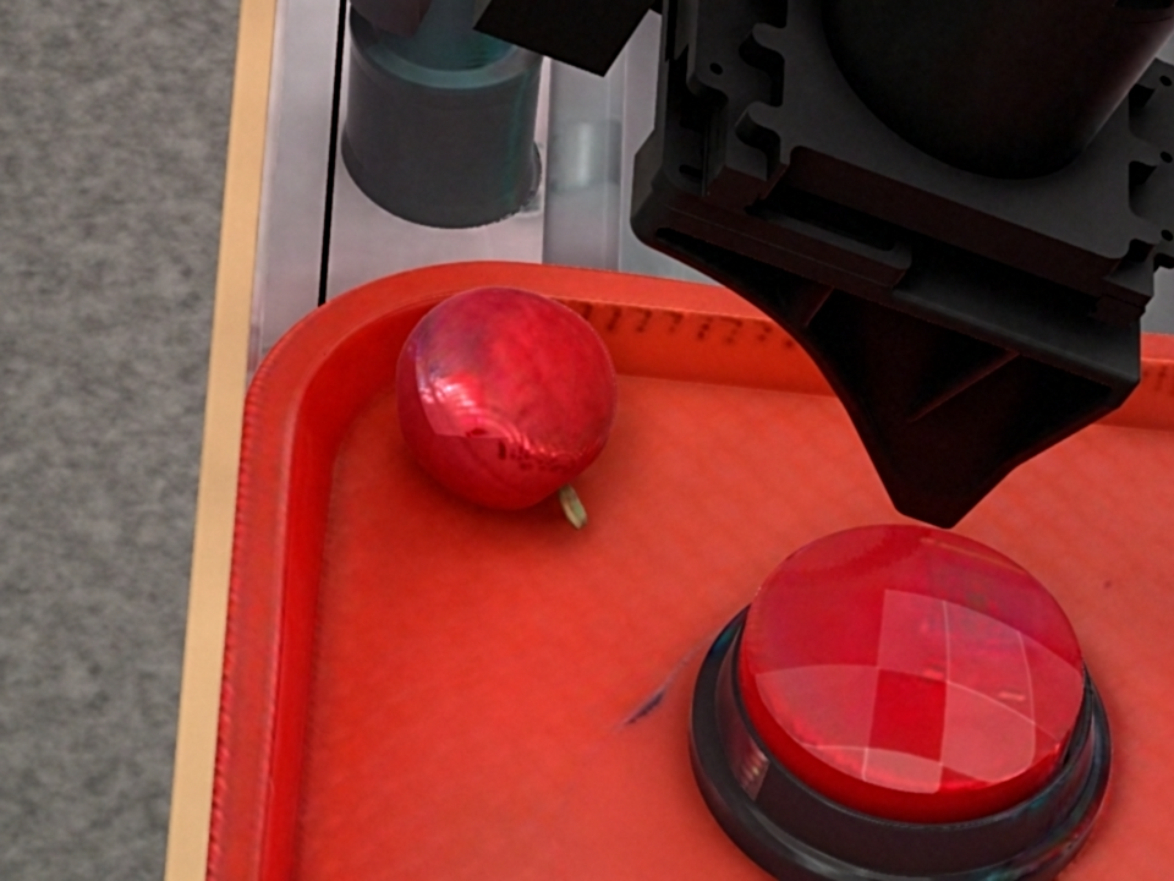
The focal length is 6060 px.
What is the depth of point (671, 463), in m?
1.304
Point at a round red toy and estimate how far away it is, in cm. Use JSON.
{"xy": [524, 378], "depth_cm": 126.0}
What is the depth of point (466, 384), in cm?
126.1
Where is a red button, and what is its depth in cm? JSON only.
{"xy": [890, 671], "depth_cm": 122.6}
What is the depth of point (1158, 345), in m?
1.327
